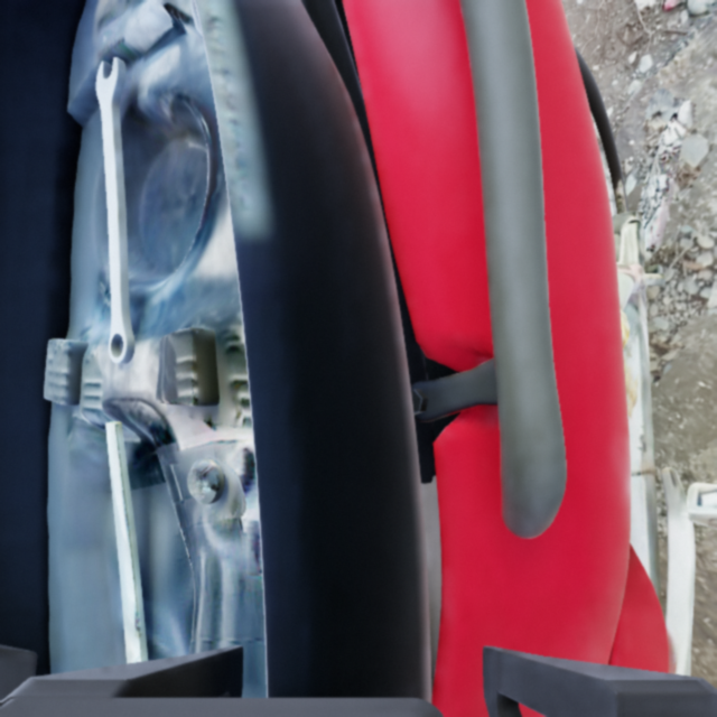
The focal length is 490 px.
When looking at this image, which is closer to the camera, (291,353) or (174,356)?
(291,353)

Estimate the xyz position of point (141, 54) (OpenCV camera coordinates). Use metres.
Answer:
(-0.104, -0.146, 0.237)

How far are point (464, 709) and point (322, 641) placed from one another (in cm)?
13.6

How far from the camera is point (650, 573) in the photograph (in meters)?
0.48

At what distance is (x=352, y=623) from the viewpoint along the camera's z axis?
0.402ft

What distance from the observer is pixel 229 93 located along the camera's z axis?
0.13 metres

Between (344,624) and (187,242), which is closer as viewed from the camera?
(344,624)

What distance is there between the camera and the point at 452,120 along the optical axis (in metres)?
0.19

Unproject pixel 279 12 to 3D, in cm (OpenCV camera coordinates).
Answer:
(-2.5, -11.0, 15.7)

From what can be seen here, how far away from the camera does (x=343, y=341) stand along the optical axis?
0.14 metres

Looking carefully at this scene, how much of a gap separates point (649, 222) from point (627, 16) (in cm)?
33.8

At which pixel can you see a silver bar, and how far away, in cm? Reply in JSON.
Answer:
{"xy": [124, 511], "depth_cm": 21.7}

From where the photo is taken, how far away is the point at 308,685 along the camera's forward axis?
4.33 inches

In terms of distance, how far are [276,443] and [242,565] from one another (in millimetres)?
78

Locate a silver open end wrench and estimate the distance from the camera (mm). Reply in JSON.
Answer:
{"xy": [114, 179], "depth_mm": 224}

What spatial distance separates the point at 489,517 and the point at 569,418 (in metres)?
0.06

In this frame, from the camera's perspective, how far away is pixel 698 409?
656 millimetres

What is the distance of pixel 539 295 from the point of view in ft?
0.55

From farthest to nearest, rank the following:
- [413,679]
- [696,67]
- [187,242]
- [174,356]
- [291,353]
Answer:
1. [696,67]
2. [187,242]
3. [174,356]
4. [413,679]
5. [291,353]
